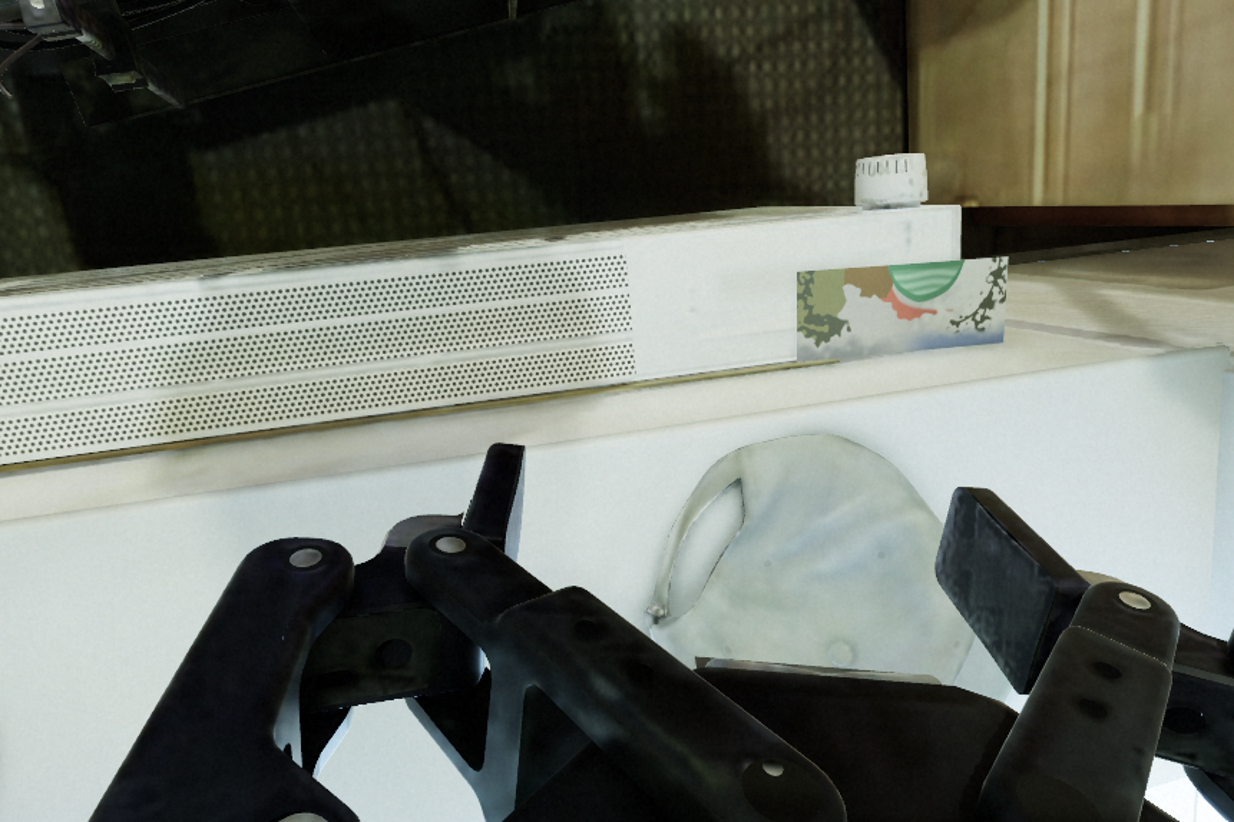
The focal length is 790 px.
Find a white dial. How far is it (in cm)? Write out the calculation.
Location: (874, 185)
Endpoints: (855, 181), (926, 181)
Apparent size = 926 - 855 = 71 px
True size ≈ 5.9 cm
Distance from the camera = focal length · true size / apparent size = 790 · 5.9 / 71 = 65.6 cm
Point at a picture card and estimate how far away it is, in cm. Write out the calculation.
Location: (972, 315)
Endpoints: (899, 265), (905, 351)
Apparent size = √((905 - 899)² + (351 - 265)²) = 86 px
True size ≈ 7.6 cm
Distance from the camera = focal length · true size / apparent size = 790 · 7.6 / 86 = 69.8 cm
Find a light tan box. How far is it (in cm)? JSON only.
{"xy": [1177, 32], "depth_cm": 80.8}
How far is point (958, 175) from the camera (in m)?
1.191
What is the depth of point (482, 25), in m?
1.040
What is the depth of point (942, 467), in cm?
52.2
